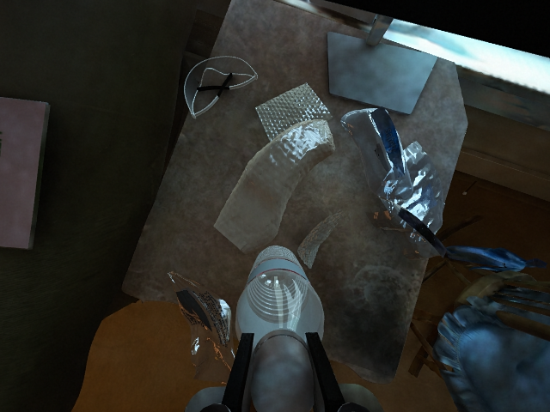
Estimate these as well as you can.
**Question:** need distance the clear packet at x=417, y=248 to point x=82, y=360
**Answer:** 60.8 cm

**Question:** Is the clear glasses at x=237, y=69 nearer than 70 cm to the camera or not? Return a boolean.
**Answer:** true

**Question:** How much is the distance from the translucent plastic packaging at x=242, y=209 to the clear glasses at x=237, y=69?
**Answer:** 27.3 cm

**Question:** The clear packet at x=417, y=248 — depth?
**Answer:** 28.9 cm

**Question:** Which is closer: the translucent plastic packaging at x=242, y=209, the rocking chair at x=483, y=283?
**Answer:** the translucent plastic packaging

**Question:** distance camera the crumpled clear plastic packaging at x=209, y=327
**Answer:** 29.0 cm

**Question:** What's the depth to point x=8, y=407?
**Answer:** 22.0 cm

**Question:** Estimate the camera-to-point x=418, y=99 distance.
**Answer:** 34.8 cm

